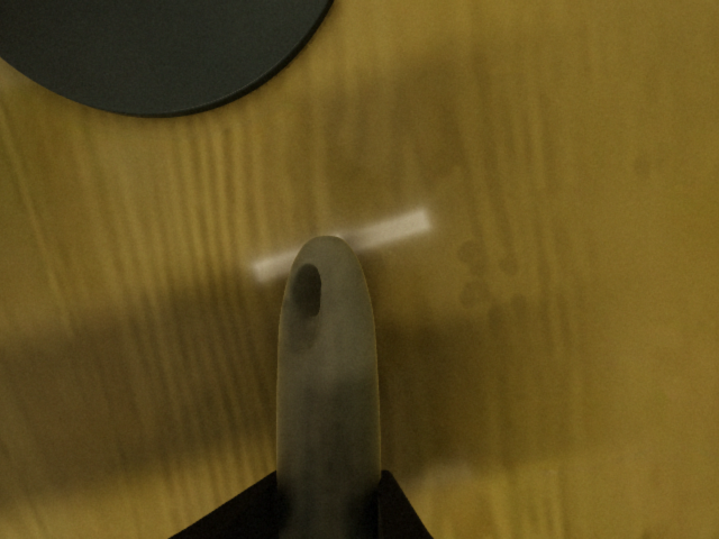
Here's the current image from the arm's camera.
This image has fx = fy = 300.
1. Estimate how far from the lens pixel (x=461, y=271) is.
I'd say 10.7 centimeters.
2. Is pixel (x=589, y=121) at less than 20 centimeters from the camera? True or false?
True
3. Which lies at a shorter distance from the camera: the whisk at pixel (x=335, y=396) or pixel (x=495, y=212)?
The nearer one is the whisk at pixel (x=335, y=396).
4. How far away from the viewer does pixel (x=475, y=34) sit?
About 9.7 centimeters from the camera.
